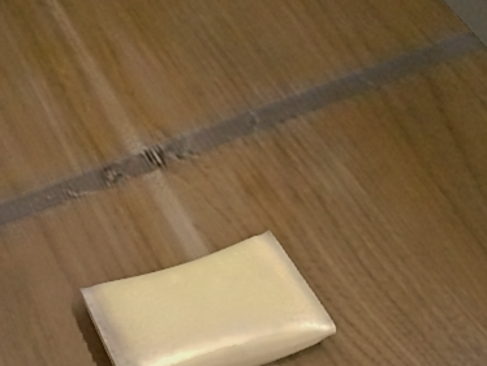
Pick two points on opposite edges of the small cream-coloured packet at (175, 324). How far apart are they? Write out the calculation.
True span ≈ 10.7 cm
Edge pixels: (104, 347), (307, 284)
Span in the image = √((307 − 104)² + (347 − 284)²) = 213 px
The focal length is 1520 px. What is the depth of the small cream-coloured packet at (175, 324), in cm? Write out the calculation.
Depth = focal length × true span ÷ span in the image = 1520 × 10.7 ÷ 213 = 76.4 cm
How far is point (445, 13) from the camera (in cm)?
95.1
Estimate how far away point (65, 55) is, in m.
0.965
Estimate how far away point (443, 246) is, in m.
0.811
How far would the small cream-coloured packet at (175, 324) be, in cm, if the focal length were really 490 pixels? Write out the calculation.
Depth = focal length × true span ÷ span in the image = 490 × 10.7 ÷ 213 = 24.6 cm
